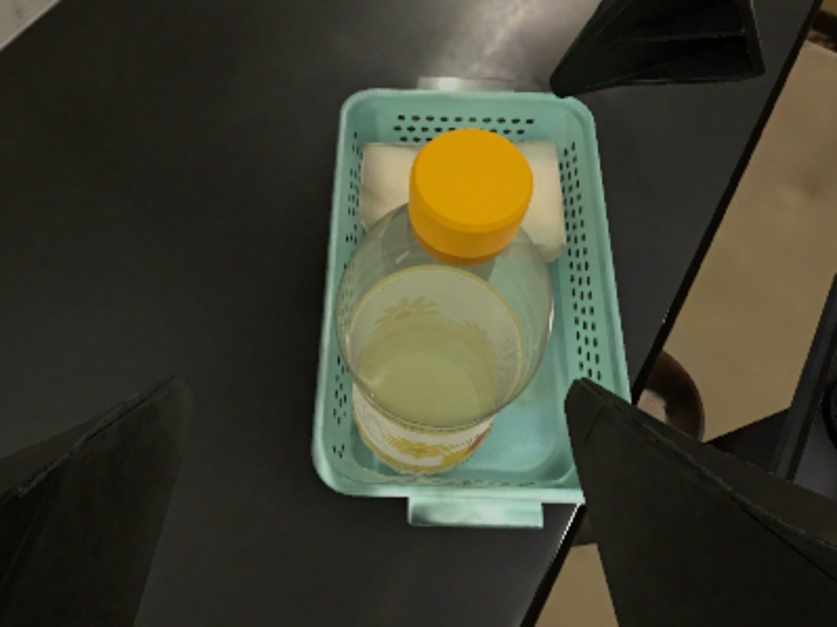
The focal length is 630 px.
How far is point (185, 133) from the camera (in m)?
0.504
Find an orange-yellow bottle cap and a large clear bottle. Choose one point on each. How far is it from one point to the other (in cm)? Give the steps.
Orange-yellow bottle cap: pixel (468, 181), depth ≈ 16.2 cm
Large clear bottle: pixel (424, 328), depth ≈ 19.9 cm
Offset in the image plane ≈ 4.2 cm
Depth offset = 19.9 - 16.2 = 3.7 cm
Total distance = sqrt(offset in the image plane^2 + depth offset^2) = sqrt(4.2^2 + 3.7^2) = 5.6 cm
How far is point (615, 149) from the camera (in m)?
0.496
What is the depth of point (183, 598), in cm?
36.3
